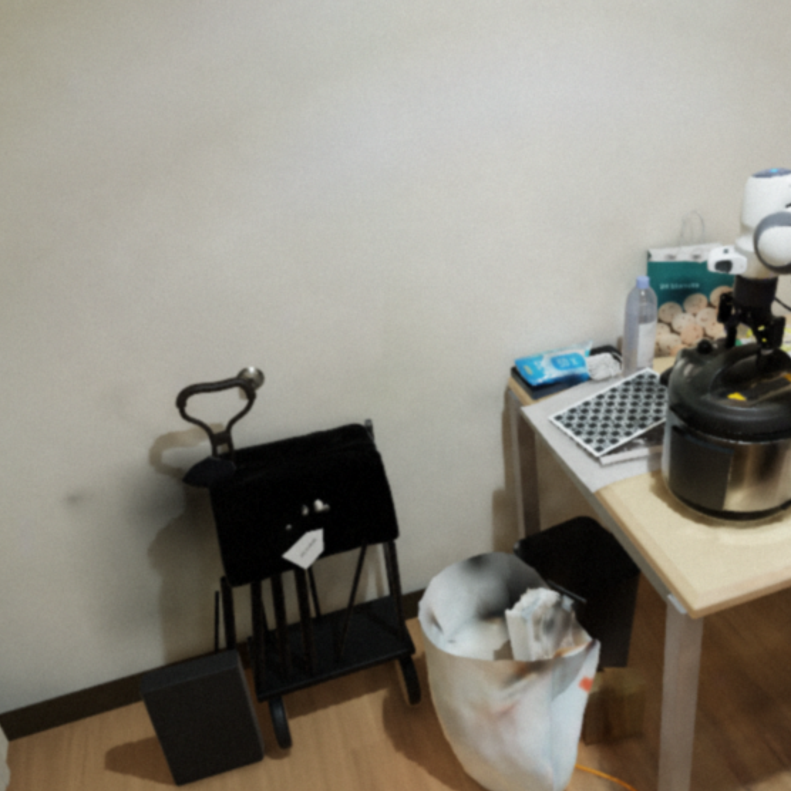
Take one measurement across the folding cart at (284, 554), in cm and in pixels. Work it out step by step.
True span ≈ 40.6 cm
Endpoints: (223, 571), (398, 525)
Span in pixels = √((398 − 223)² + (571 − 525)²) = 181 px
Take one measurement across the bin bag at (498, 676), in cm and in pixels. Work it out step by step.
True span ≈ 52.8 cm
Endpoints: (475, 780), (524, 562)
Span in pixels = √((524 − 475)² + (780 − 562)²) = 223 px
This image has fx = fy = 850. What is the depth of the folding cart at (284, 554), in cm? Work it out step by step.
Distance = focal length × true span ÷ span in pixels = 850 × 40.6 ÷ 181 = 190.7 cm
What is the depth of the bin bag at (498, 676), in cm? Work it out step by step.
Distance = focal length × true span ÷ span in pixels = 850 × 52.8 ÷ 223 = 201.3 cm
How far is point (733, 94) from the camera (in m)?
2.054
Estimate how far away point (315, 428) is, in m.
2.078
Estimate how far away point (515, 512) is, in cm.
246.2
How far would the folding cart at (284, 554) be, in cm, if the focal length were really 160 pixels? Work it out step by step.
Distance = focal length × true span ÷ span in pixels = 160 × 40.6 ÷ 181 = 35.9 cm
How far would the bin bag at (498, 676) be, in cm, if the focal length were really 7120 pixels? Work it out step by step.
Distance = focal length × true span ÷ span in pixels = 7120 × 52.8 ÷ 223 = 1685.8 cm
